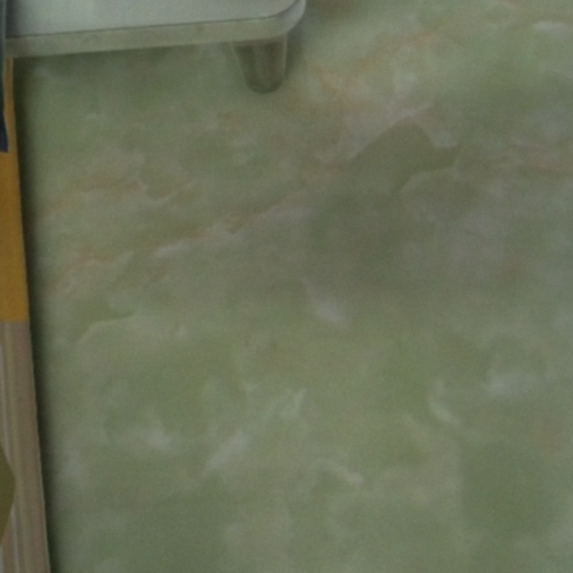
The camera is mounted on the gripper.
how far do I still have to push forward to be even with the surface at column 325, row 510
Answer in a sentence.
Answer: Depth-wise, along the approach, the surface at column 325, row 510 lies in front of the fingers by 0.101 meters.
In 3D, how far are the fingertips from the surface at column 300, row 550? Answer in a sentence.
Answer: The gap between the jaw tips and the surface at column 300, row 550 is about 0.178 meters.
